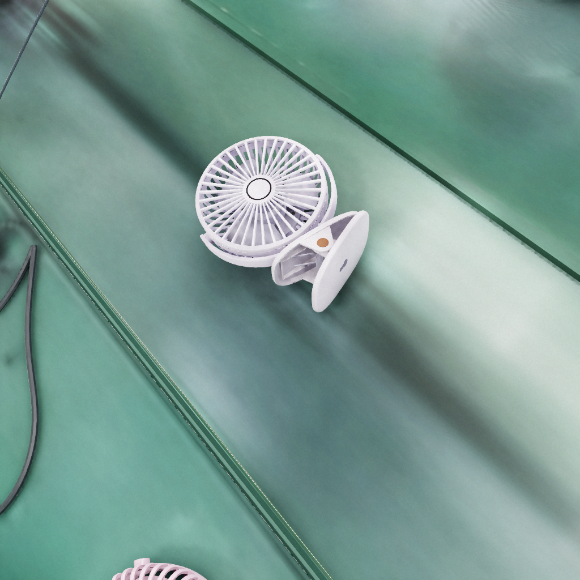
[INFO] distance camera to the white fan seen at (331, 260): 0.613 m
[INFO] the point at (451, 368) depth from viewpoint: 0.620 m
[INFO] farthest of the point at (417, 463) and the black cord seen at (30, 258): the black cord seen at (30, 258)
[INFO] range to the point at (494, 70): 0.755 m
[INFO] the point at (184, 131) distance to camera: 0.842 m
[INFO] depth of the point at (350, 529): 0.576 m
